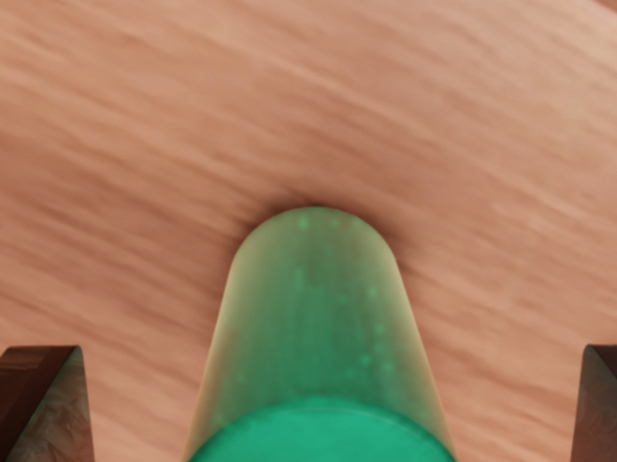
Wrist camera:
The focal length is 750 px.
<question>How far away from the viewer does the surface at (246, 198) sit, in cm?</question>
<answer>The camera is 12.4 centimeters from the surface at (246, 198).</answer>
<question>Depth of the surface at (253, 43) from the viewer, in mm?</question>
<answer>Depth: 116 millimeters.</answer>
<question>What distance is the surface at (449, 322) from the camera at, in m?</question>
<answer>Roughly 0.132 meters from the viewpoint.</answer>
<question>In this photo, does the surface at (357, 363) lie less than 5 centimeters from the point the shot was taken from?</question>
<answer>no</answer>
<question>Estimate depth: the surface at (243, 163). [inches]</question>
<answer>4.8 inches or so.</answer>
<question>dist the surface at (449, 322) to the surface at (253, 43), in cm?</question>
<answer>approx 5.9 centimeters</answer>
